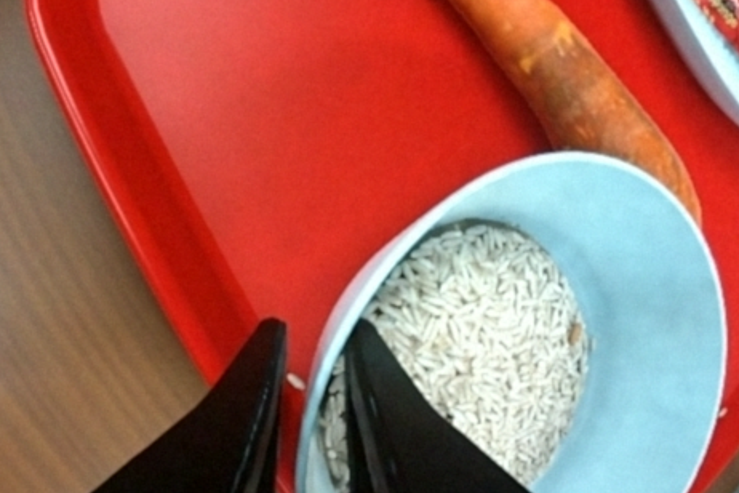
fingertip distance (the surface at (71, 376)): 7.1 centimeters
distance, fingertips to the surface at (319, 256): 3.4 centimeters
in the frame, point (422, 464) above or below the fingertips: below
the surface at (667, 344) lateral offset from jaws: right: 10.3 centimeters
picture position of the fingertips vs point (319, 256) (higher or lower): lower
